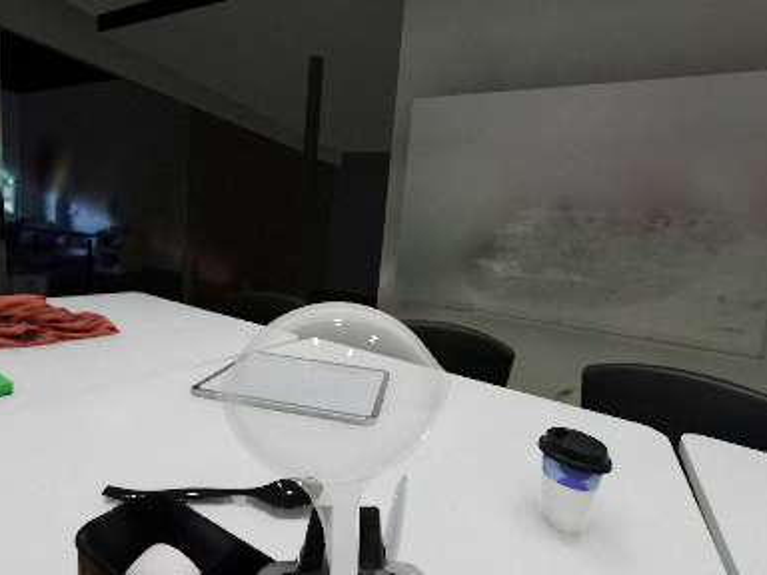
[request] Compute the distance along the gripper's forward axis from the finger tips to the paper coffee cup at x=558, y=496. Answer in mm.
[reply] 325 mm
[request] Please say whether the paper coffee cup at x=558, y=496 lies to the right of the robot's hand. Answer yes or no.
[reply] yes
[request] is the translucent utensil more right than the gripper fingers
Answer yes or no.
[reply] yes
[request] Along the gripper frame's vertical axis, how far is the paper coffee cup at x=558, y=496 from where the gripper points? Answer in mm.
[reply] down by 155 mm
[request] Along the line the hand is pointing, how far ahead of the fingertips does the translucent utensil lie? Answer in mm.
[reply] 56 mm
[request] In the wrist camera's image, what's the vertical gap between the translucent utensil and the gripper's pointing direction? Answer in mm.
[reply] down by 37 mm
